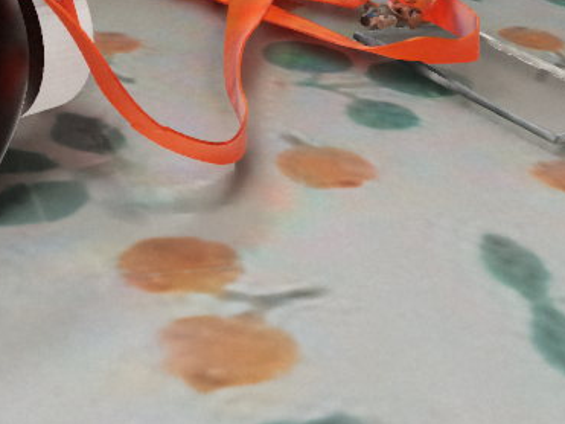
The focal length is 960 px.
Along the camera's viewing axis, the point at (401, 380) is 7.2 in out.
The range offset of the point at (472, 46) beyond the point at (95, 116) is 2.3 in.
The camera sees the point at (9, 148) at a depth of 9.6 in.
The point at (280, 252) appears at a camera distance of 8.5 in.
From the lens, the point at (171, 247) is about 8.4 in away.
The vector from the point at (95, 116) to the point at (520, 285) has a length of 4.8 in.
